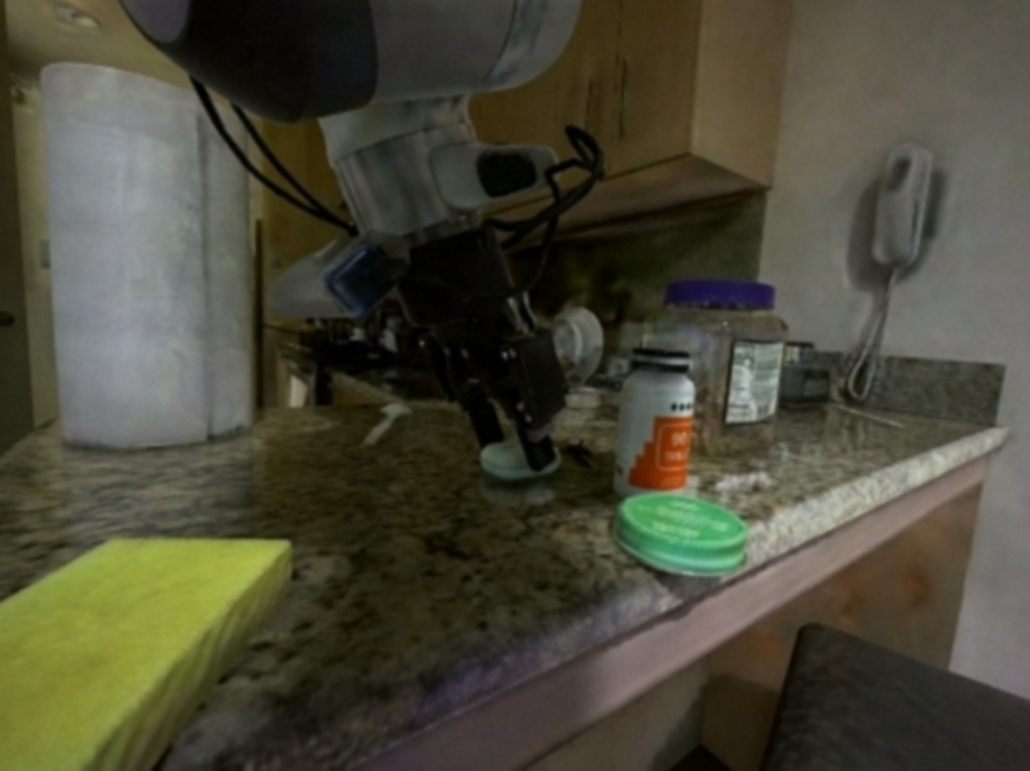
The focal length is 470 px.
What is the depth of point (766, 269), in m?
1.106
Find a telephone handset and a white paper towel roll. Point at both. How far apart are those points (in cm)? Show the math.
Telephone handset: at (897, 244), depth ≈ 85.4 cm
White paper towel roll: at (172, 323), depth ≈ 37.2 cm
Gap in the image plane ≈ 95.9 cm
Depth gap = 85.4 − 37.2 = 48.2 cm
Distance = √(gap in the image plane² + depth gap²) = √(95.9² + 48.2²) = 107.3 cm
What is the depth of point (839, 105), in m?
0.975
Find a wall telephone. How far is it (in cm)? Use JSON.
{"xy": [920, 190], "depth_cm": 84.9}
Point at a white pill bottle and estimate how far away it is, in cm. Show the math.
Pixel: (652, 460)
Edges: (618, 432), (689, 439)
Apparent size = √((689 − 618)² + (439 − 432)²) = 71 px
True size ≈ 4.8 cm
Distance from the camera = focal length × true size ÷ apparent size = 470 × 4.8 ÷ 71 = 31.8 cm
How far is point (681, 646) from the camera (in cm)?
29.3
